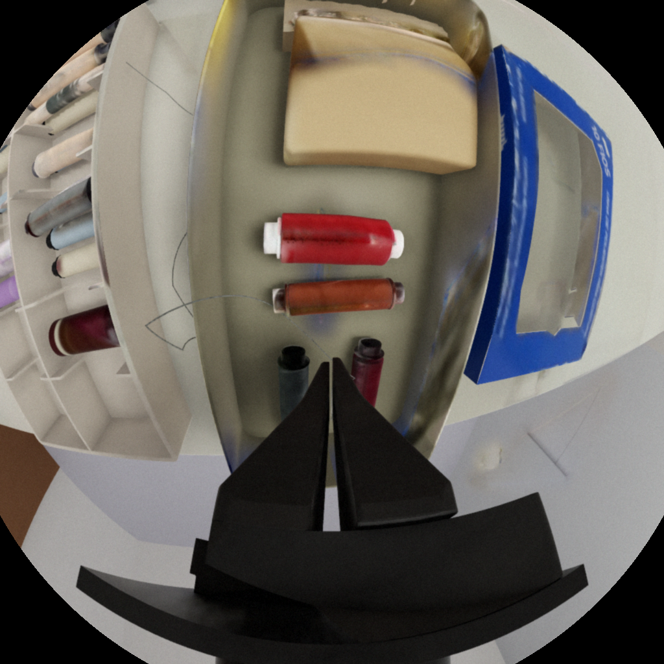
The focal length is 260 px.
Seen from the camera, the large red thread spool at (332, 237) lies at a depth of 10 cm.
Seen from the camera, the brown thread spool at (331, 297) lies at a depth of 11 cm.
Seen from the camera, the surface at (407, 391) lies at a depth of 16 cm.
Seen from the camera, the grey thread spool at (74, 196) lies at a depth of 6 cm.
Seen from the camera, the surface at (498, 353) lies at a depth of 12 cm.
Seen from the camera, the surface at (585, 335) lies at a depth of 14 cm.
